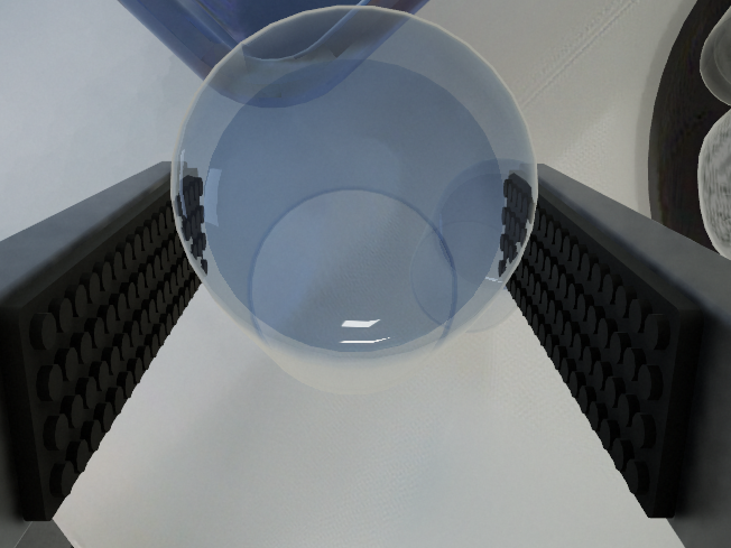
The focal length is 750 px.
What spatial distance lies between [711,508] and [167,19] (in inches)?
10.86

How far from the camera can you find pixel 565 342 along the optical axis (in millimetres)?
91

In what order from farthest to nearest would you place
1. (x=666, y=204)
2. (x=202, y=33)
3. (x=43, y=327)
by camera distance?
(x=666, y=204) > (x=202, y=33) > (x=43, y=327)

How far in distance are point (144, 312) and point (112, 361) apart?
1.3cm

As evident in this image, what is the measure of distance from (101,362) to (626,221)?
6.1 centimetres

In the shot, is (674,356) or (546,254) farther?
(546,254)

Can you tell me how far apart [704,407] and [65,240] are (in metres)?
0.063

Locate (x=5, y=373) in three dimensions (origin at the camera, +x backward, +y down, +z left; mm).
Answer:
(-62, 8, 30)

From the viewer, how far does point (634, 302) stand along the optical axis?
6.9 cm

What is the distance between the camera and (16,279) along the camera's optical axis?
6.5 centimetres

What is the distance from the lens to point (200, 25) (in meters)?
0.291

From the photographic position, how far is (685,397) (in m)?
0.064

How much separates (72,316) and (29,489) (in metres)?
0.015

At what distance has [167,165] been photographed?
12.5cm

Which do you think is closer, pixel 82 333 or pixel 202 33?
pixel 82 333

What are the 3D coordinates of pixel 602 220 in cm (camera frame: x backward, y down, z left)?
(-8.9, -0.6, -2.8)

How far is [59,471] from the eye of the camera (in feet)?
0.220

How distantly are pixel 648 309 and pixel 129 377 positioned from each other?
0.057 meters

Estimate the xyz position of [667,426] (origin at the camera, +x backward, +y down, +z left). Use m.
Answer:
(-0.064, 0.013, -0.026)

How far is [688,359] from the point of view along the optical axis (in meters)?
0.063

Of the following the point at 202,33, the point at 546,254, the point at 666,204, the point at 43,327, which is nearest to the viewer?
the point at 43,327

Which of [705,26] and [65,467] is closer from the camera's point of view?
[65,467]

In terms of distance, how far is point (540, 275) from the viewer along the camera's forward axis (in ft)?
0.354
